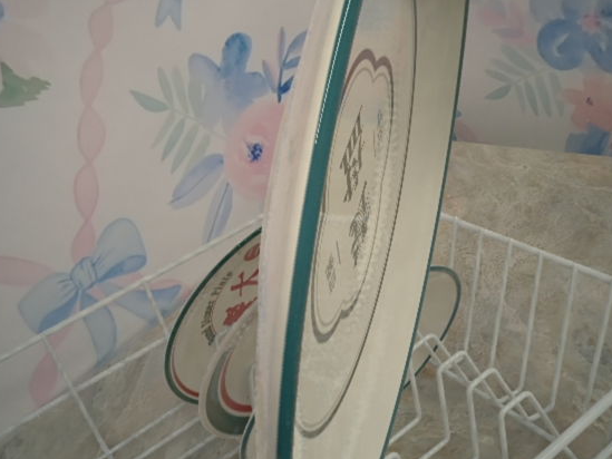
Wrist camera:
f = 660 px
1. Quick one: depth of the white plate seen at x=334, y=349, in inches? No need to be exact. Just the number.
7
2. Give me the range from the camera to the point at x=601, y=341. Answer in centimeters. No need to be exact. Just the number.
39
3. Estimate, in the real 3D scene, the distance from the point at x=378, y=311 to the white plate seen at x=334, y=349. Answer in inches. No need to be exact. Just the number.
2
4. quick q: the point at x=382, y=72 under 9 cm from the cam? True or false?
False
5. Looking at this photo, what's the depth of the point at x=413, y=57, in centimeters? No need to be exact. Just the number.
19
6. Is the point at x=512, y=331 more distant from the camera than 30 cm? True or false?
True
